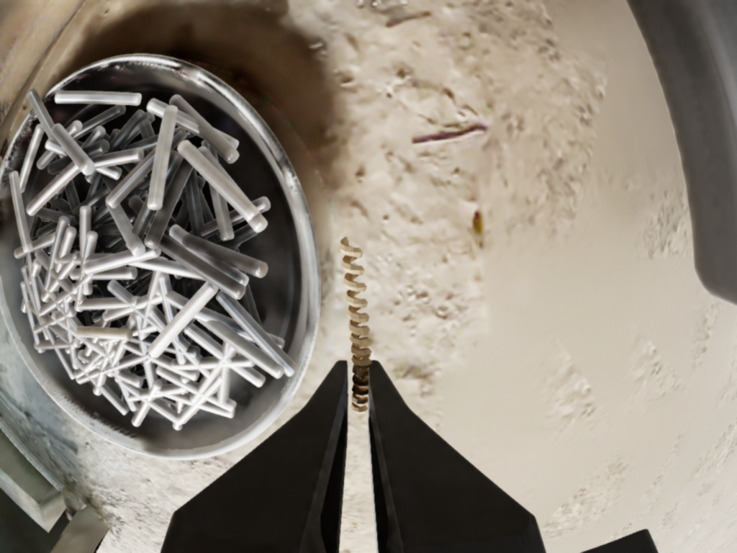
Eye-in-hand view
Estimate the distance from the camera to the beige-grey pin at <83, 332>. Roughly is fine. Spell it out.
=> seventeen centimetres
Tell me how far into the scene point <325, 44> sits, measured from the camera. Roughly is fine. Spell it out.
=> seventeen centimetres
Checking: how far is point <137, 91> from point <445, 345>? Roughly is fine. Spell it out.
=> twenty-five centimetres
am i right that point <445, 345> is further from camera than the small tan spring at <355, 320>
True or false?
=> true
